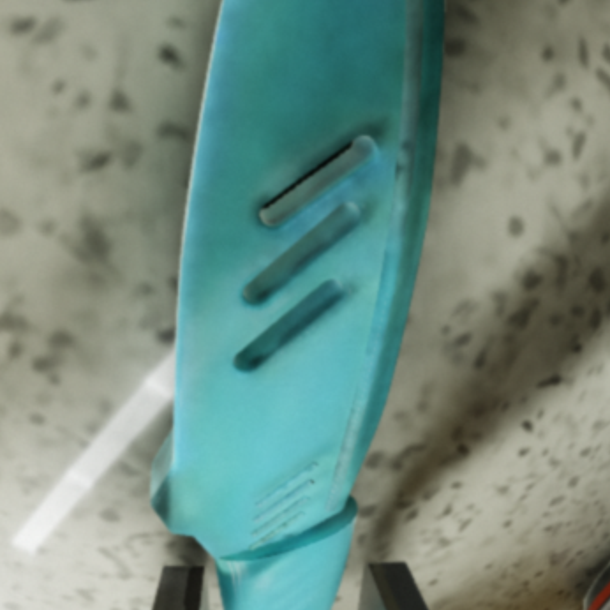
Operator: Point (41,559) and point (520,7): which is further from the camera?
Robot: Point (41,559) is further.
Operator: Next, the distance between point (126,453) and point (270,462). Roughly is fine.
Robot: Approximately 2 centimetres.
Operator: Give me the depth of point (110,545). Roughly is fine.
Robot: Its depth is about 7 centimetres.
Operator: Is point (170,464) in excess of 3 centimetres from the lens? Write 1 for yes and 0 for no.
Robot: 1
Operator: Need depth of the blue knife at (247,461) from the camera. Roughly is fine.
Robot: Close to 6 centimetres.
Operator: Distance from camera to point (270,462): does it exceed 10 centimetres? Write 1 for yes and 0 for no.
Robot: 0
Operator: Determine the distance from the blue knife at (247,461) to point (41,559). Roughly is fine.
Robot: Best guess: 5 centimetres.
